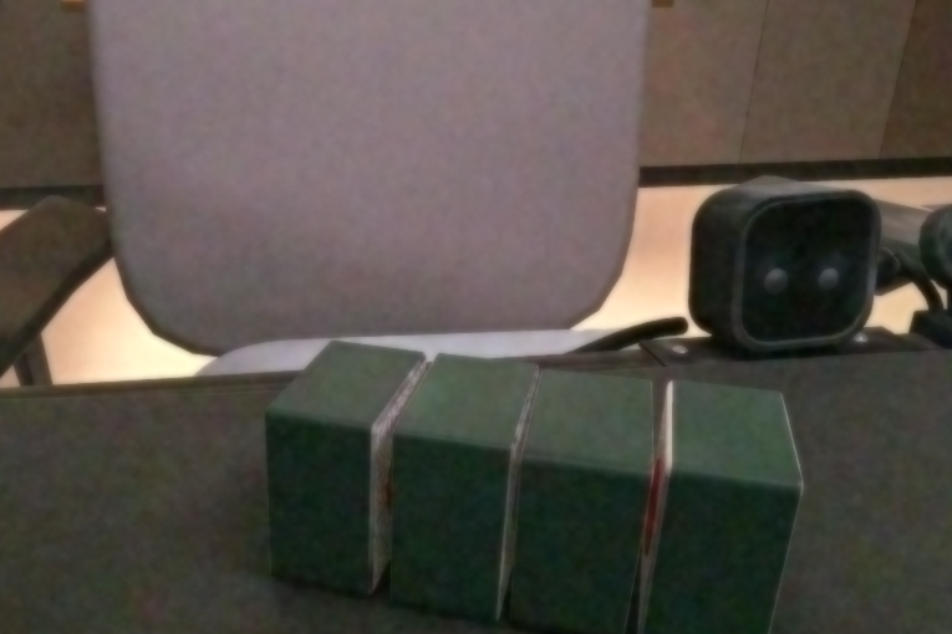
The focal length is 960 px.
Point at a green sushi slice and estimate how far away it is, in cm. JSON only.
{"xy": [607, 439], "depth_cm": 16.4}
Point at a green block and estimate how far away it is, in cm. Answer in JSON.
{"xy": [688, 577], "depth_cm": 16.1}
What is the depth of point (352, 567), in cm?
18.2
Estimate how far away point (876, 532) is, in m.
0.206
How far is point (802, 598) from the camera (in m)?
0.185
